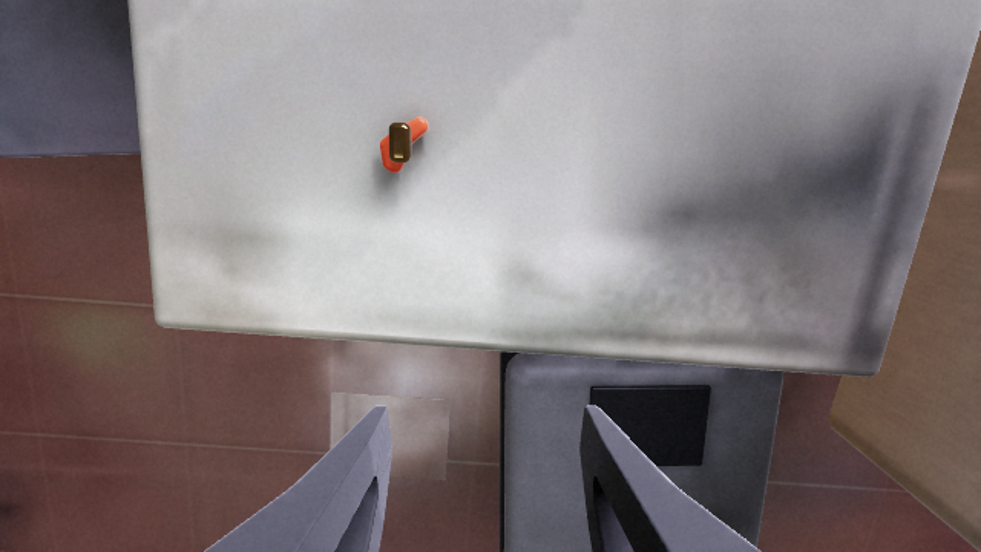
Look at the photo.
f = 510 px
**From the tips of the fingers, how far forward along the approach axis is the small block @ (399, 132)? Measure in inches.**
3.7in

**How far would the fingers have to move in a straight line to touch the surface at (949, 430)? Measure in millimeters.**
329mm

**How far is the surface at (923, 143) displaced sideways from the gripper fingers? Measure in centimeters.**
right: 16.8cm

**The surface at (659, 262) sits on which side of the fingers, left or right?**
right

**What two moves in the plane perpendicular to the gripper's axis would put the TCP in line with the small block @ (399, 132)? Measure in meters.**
left: 0.031m, up: 0.044m

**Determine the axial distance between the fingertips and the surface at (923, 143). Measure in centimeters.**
11.0cm

